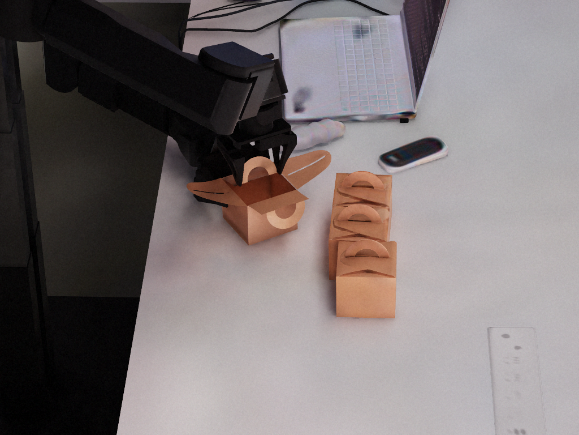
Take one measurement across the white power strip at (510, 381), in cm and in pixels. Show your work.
Physical span ≈ 7.9 cm
Opposite edges: (490, 383), (541, 379)
Span in the image = sqrt((541 - 490)^2 + (383 - 379)^2) = 51 px
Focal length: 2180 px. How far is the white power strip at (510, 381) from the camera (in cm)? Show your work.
Distance from the camera = focal length * physical span / span in the image = 2180 * 7.9 / 51 = 337.7 cm
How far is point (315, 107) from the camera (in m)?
4.01
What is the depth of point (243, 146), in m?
3.79
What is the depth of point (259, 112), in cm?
357.5
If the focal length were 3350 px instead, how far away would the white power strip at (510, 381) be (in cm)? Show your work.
Distance from the camera = focal length * physical span / span in the image = 3350 * 7.9 / 51 = 518.9 cm
